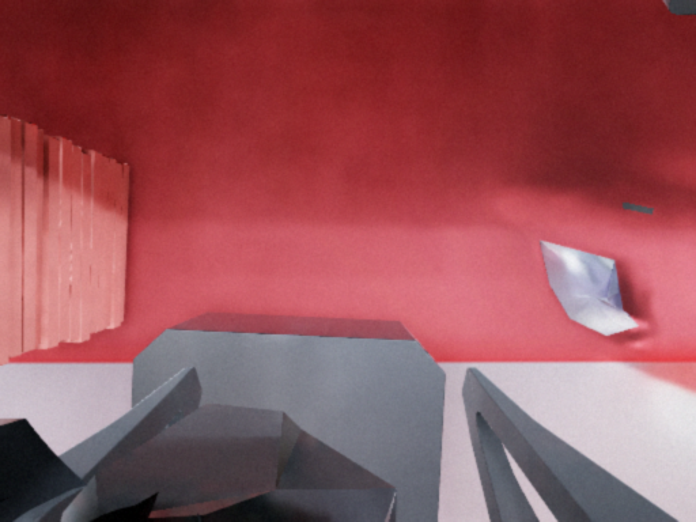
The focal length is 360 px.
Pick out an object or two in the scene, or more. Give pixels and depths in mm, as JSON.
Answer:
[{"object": "crumpled plastic bag", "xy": [578, 291], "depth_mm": 916}]

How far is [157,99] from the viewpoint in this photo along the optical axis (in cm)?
92.7

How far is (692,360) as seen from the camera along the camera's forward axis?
0.947m

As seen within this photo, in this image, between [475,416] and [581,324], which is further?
[581,324]

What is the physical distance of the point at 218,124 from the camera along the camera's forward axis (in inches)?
36.57

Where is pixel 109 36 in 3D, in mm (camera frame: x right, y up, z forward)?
(-607, 572, 924)

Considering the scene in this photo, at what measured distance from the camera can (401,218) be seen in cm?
93.6

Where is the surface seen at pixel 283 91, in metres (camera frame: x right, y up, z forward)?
(-0.165, 0.433, 0.928)

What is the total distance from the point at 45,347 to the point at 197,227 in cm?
39.7

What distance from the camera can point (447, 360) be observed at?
94.3cm

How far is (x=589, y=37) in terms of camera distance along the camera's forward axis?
931 millimetres

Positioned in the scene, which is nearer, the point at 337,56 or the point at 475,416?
the point at 475,416

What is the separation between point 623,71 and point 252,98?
3.131 feet

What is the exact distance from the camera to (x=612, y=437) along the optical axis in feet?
3.114

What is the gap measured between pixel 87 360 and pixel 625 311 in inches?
55.11

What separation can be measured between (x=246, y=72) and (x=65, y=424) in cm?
102.0

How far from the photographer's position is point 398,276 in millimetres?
939

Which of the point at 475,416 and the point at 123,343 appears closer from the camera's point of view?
the point at 475,416
